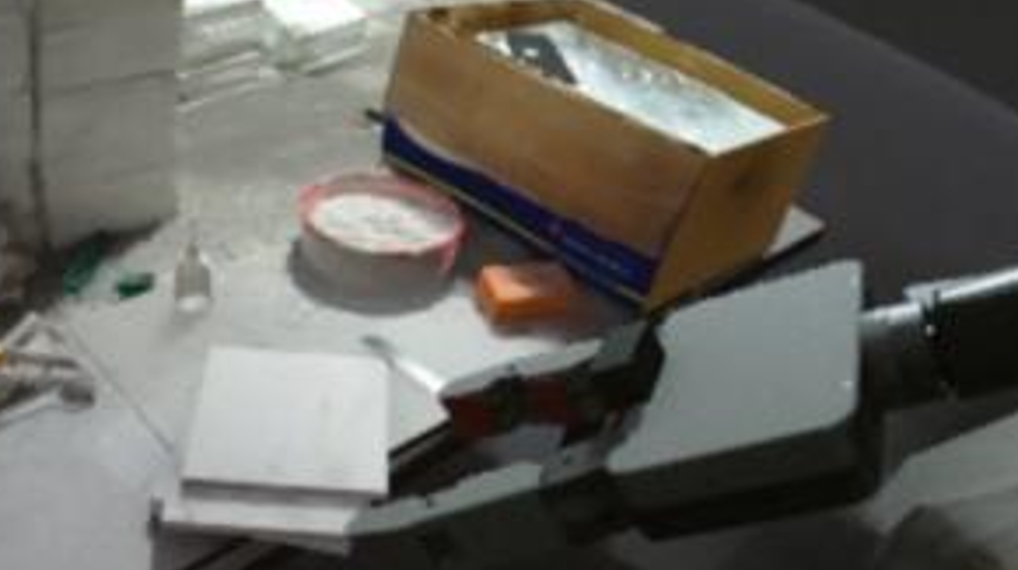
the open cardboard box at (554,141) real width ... 19.9 in.
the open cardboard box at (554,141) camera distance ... 36.8 in.
